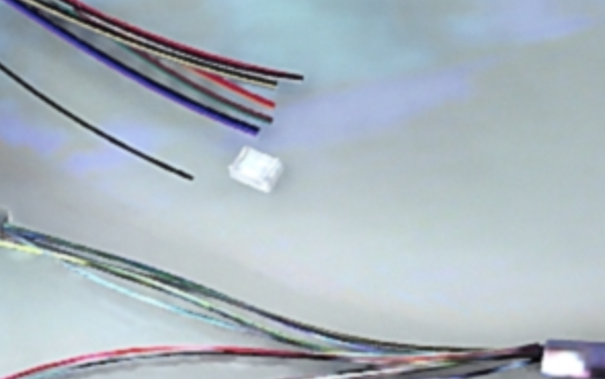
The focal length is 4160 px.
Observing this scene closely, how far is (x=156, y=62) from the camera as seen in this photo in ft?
2.75

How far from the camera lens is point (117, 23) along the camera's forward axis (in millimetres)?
843

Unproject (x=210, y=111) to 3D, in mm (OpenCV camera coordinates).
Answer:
(-18, -16, 828)

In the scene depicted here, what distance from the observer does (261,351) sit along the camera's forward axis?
31.14 inches

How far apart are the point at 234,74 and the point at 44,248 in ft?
0.17

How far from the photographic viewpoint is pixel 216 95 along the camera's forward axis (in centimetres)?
83.2

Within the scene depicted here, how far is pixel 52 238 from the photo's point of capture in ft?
2.67

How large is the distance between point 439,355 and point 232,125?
0.242 ft

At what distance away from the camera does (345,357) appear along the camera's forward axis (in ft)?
2.58

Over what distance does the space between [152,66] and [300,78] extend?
32 millimetres

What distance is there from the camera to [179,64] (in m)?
0.84

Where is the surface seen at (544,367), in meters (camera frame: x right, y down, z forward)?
(0.045, 0.033, 0.780)

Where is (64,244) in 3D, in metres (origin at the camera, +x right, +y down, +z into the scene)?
(-0.047, 0.011, 0.813)

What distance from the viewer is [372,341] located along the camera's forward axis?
79.1cm

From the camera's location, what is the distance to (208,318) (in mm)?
798
